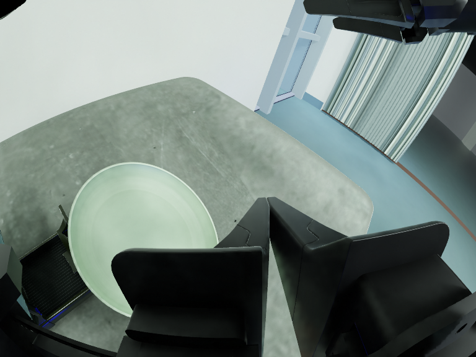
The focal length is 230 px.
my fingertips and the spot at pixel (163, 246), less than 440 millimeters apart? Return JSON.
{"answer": true}

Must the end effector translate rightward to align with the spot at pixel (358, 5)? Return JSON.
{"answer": true}

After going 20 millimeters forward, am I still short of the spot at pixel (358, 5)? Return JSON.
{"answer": true}

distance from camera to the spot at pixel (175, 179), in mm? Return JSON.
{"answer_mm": 314}

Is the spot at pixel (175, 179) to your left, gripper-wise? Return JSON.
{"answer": true}

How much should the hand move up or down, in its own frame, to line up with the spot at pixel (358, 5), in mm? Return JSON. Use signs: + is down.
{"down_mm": -116}

